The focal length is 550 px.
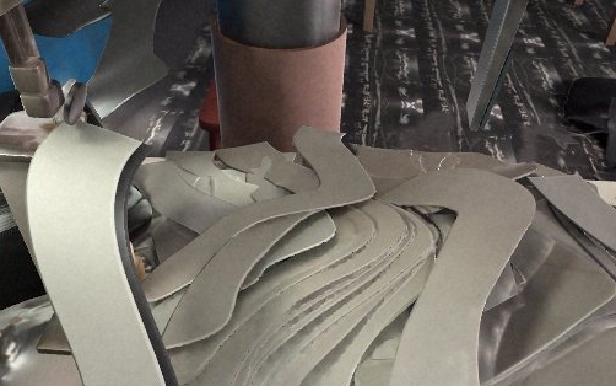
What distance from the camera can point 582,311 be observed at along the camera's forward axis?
34.2 centimetres

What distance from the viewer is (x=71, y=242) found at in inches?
10.88

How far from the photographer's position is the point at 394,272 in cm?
36.0

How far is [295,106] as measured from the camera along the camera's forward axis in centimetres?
69.5

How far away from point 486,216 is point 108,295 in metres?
0.246

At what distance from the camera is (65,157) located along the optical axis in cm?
30.2

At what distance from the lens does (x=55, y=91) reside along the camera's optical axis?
0.292 meters

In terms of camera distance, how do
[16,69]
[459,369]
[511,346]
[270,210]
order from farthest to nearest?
1. [270,210]
2. [511,346]
3. [459,369]
4. [16,69]

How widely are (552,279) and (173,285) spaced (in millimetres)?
263

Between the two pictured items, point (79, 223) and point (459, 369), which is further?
point (459, 369)

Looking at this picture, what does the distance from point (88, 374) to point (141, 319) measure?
0.118ft

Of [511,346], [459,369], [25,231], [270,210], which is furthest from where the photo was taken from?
[270,210]

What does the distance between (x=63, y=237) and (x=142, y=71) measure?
0.627ft

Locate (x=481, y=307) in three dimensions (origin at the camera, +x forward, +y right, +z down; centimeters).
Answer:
(32.5, 10.3, 6.8)

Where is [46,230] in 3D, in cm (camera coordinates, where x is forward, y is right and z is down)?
(28.1, -13.2, 1.9)

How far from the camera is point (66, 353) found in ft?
1.356

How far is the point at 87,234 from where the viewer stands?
10.87 inches

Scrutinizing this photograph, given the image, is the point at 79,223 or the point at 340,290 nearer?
the point at 79,223

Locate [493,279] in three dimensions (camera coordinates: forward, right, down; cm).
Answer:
(33.7, 11.5, 5.3)

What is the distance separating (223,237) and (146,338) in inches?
6.26

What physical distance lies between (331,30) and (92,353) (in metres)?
0.511

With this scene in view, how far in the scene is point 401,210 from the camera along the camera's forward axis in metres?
0.404

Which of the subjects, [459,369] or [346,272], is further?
[346,272]
